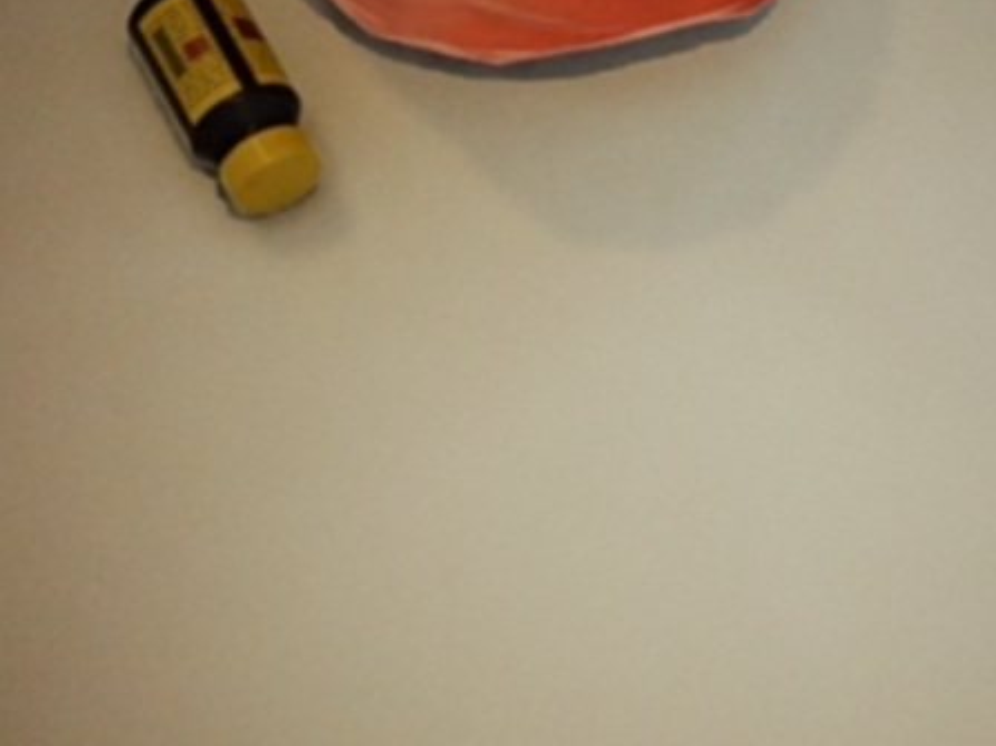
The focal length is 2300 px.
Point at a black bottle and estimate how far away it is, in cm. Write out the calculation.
Location: (228, 52)
Edge pixels: (158, 93), (262, 35)
Size in the image = √((262 - 158)² + (93 - 35)²) = 119 px
Actual size ≈ 5.1 cm
Distance from the camera = focal length × actual size / size in the image = 2300 × 5.1 / 119 = 98.6 cm
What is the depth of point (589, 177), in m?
1.035
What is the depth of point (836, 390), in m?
1.002
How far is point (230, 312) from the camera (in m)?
0.987
